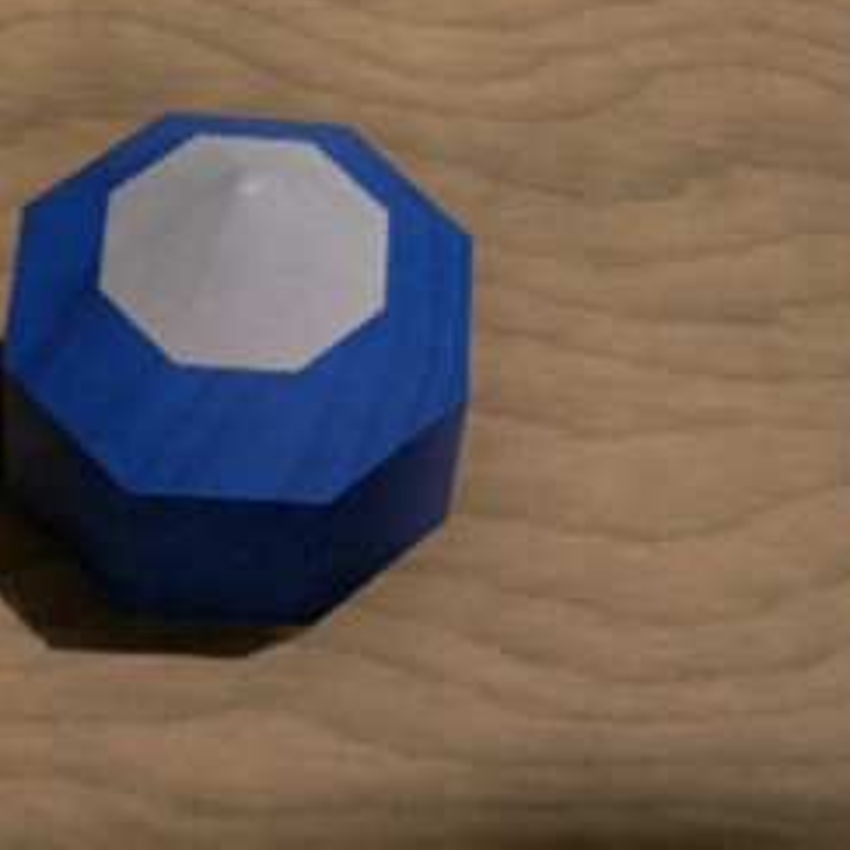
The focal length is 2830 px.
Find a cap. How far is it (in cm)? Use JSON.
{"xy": [222, 344], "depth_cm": 22.2}
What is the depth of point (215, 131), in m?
0.238
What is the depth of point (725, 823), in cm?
23.4
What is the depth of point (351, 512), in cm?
22.9
